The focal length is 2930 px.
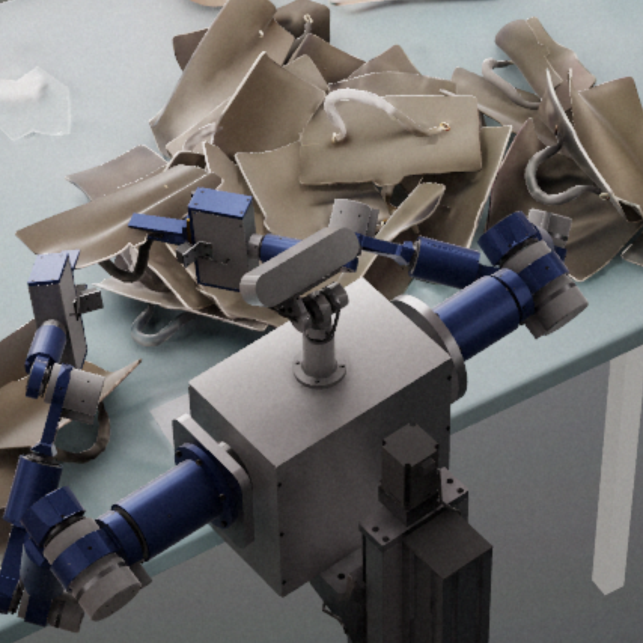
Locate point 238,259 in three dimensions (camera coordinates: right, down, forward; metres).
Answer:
(-0.118, -0.088, 4.174)

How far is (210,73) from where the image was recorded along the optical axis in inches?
188.06

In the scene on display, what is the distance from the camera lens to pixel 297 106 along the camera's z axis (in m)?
4.713

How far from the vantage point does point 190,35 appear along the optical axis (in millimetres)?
4816

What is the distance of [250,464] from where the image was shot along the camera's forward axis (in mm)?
3611

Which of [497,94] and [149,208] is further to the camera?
[497,94]

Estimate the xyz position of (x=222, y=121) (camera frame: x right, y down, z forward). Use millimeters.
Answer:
(-158, -319, 4660)

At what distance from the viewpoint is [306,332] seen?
11.786ft

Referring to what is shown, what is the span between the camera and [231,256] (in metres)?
4.174

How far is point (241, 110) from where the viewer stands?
4680 mm

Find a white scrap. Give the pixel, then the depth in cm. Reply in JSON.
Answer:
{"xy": [45, 113], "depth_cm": 483.8}

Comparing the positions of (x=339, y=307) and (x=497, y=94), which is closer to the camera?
(x=339, y=307)

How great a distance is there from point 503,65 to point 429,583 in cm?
149.6

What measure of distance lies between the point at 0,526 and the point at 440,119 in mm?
985

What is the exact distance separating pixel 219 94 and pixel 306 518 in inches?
50.59

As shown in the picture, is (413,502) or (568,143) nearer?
(413,502)

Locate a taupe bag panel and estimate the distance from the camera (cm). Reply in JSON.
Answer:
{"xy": [103, 241], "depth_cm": 418.8}

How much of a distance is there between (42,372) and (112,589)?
41.3 centimetres

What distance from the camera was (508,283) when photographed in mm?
3818
